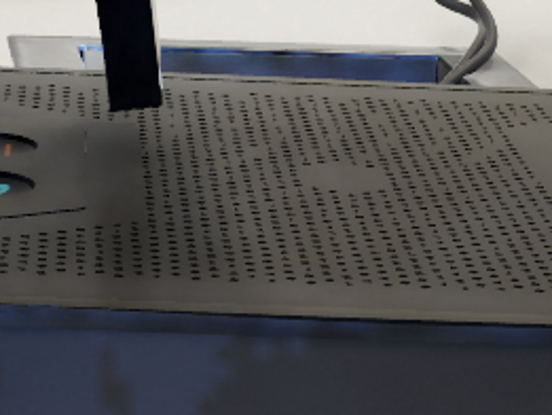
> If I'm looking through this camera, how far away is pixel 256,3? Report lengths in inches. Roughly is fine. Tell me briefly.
Around 32 inches.
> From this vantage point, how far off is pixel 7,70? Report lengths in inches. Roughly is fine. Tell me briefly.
Around 14 inches.
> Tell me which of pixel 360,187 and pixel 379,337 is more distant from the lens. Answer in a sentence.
The farther one is pixel 360,187.
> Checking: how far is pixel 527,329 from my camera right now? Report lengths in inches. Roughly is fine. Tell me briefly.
10 inches, roughly.
